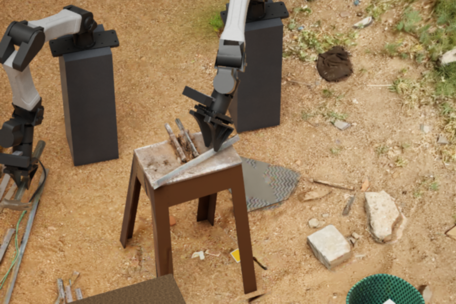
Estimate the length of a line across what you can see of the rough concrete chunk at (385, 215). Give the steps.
Real size ≈ 9.7 cm
Edges: (366, 216), (399, 215)
Size in pixels = √((399 − 366)² + (216 − 215)²) = 33 px
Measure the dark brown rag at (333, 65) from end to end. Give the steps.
Real size ≈ 11.7 cm
Edges: (318, 72), (349, 58)
Size in pixels = √((349 − 318)² + (72 − 58)²) = 34 px
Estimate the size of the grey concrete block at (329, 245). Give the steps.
Real size ≈ 12.3 cm
Edges: (316, 231), (344, 260)
Size in pixels = √((344 − 316)² + (260 − 231)²) = 40 px
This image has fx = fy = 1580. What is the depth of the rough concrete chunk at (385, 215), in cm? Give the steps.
Distance = focal length × real size ÷ size in pixels = 1580 × 9.7 ÷ 33 = 464.4 cm
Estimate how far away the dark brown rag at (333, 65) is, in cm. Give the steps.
Distance = focal length × real size ÷ size in pixels = 1580 × 11.7 ÷ 34 = 543.7 cm
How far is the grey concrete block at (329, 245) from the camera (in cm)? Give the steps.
Distance = focal length × real size ÷ size in pixels = 1580 × 12.3 ÷ 40 = 485.9 cm
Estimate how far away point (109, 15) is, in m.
5.382
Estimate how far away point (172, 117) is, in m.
5.031
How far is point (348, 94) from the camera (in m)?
5.064
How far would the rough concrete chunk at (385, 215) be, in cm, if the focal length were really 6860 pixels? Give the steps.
Distance = focal length × real size ÷ size in pixels = 6860 × 9.7 ÷ 33 = 2016.4 cm
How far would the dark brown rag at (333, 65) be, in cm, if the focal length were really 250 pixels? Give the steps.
Distance = focal length × real size ÷ size in pixels = 250 × 11.7 ÷ 34 = 86.0 cm
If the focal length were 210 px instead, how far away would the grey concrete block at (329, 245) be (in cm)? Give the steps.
Distance = focal length × real size ÷ size in pixels = 210 × 12.3 ÷ 40 = 64.6 cm
